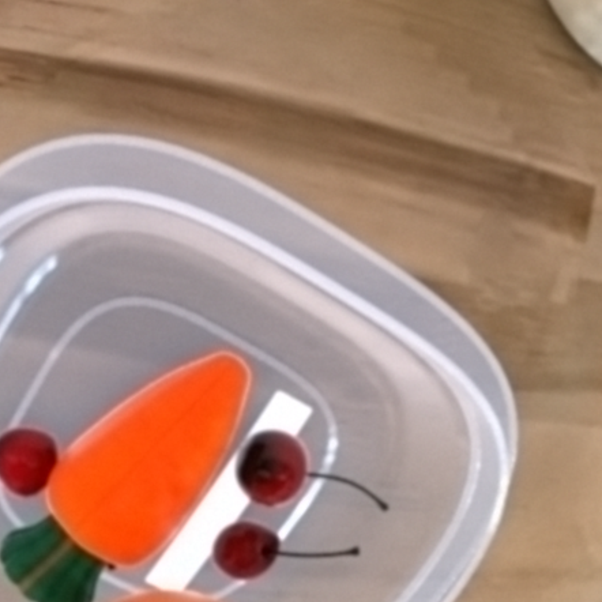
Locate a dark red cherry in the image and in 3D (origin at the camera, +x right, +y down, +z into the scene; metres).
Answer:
[240,548], at (-0.016, 0.077, 0.178)

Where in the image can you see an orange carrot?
(158, 486)

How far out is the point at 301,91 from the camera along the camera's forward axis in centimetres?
18.1

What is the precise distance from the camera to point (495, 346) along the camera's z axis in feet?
0.686

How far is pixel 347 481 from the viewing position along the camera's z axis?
0.187 m

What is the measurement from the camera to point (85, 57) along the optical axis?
0.166m

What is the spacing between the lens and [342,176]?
188 mm

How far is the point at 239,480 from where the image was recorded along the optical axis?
0.174 metres

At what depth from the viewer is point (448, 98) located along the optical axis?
0.191 meters

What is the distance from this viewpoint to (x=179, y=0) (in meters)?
0.168

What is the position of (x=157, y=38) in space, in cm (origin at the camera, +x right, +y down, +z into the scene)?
(-4.2, -8.0, 16.9)

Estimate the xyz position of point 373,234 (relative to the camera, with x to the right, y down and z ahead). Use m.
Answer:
(0.023, -0.021, 0.193)
